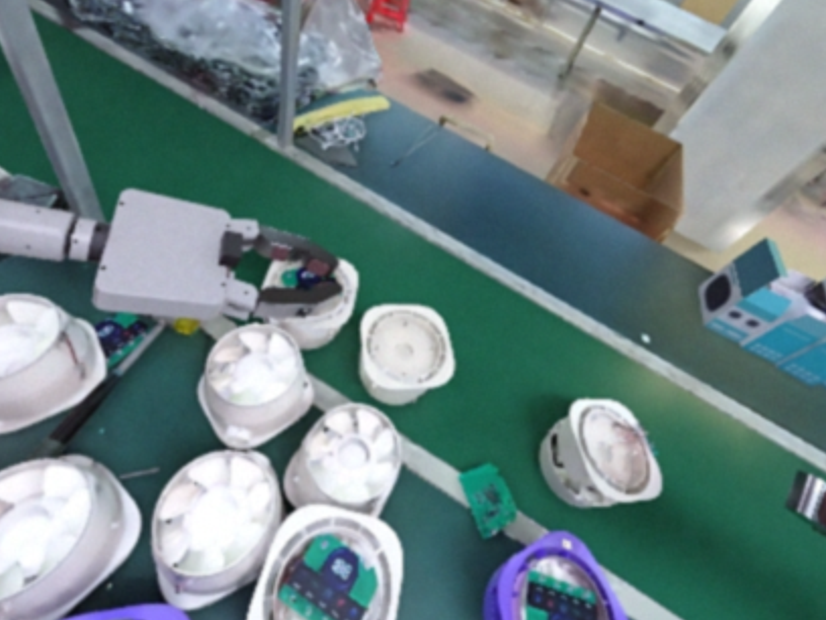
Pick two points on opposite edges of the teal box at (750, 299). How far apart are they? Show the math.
Real span ~ 15.8 cm
Opposite edges: (727, 264), (767, 324)
Apparent span = sqrt((767 - 727)**2 + (324 - 264)**2) = 72 px
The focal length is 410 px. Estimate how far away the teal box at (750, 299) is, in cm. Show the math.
Distance = focal length * real span / apparent span = 410 * 15.8 / 72 = 90.0 cm
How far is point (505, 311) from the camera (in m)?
0.853
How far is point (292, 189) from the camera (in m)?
0.912
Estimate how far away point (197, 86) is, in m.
1.048
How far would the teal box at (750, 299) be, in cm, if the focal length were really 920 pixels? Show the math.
Distance = focal length * real span / apparent span = 920 * 15.8 / 72 = 201.9 cm
